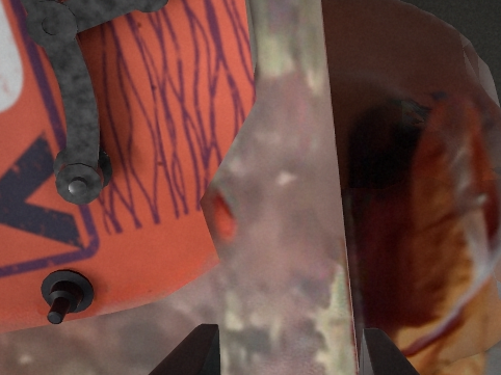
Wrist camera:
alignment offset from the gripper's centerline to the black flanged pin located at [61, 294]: Left by 64 millimeters, down by 42 millimeters
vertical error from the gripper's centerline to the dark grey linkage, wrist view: Up by 16 millimeters
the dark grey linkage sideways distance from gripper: Left by 50 millimeters
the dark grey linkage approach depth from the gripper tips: 70 millimeters
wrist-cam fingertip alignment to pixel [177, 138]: Left by 30 millimeters, up by 1 millimeter
